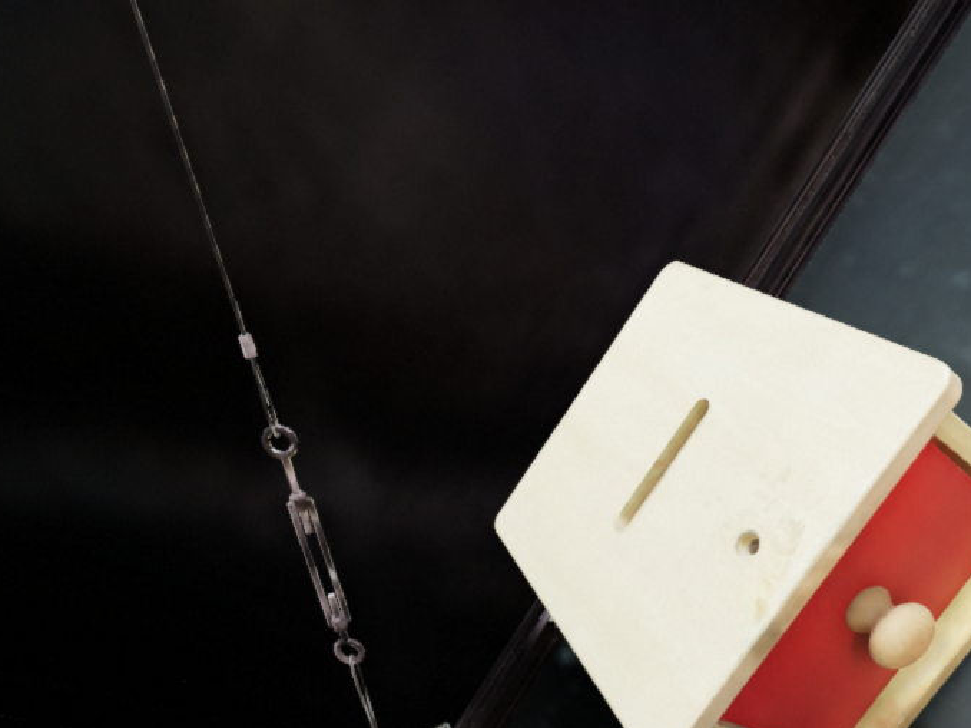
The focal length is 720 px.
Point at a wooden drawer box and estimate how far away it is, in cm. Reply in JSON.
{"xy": [736, 465], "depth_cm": 24.5}
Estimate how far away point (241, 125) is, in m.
0.293
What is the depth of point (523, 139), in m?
0.343
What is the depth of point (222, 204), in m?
0.300
